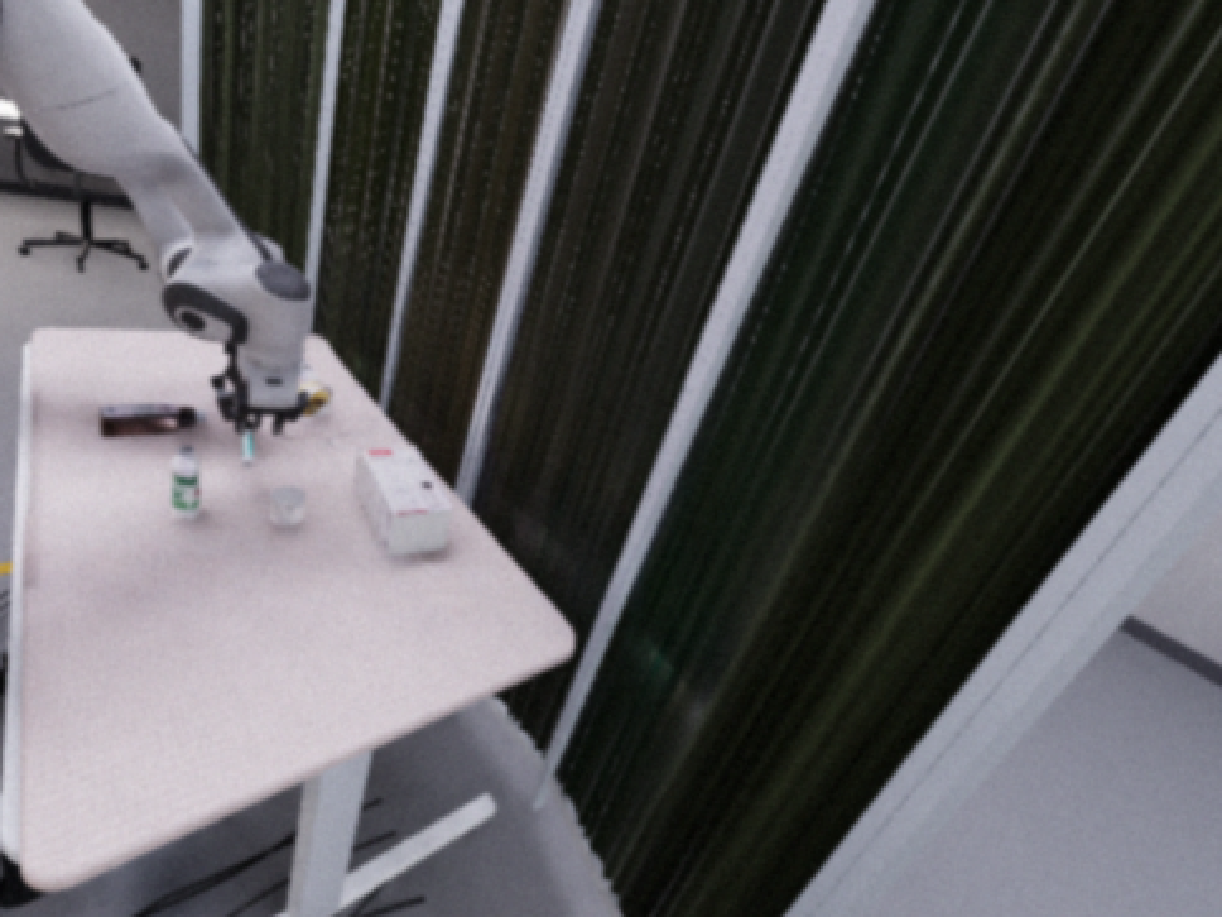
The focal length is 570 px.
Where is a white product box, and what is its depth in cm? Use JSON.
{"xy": [410, 511], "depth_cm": 89.5}
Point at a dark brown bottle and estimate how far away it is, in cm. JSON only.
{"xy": [147, 423], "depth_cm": 101.5}
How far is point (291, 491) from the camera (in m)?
0.920
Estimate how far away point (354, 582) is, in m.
0.845
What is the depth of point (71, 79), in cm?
54.8
